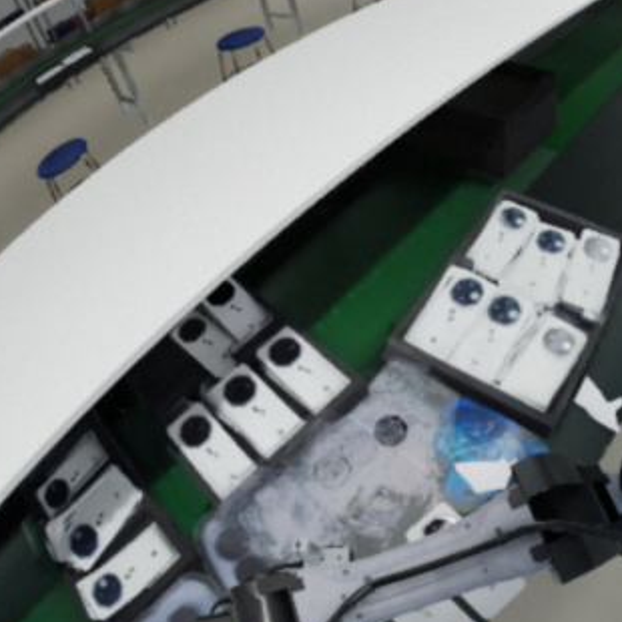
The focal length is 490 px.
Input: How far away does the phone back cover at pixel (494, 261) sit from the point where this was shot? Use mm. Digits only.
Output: 829
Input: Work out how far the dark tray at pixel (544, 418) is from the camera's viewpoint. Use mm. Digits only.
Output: 625
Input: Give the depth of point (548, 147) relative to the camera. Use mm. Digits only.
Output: 1051
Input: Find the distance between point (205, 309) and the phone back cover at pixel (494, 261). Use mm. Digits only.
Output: 554
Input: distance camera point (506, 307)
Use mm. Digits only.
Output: 742
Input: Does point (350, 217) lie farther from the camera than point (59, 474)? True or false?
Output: True
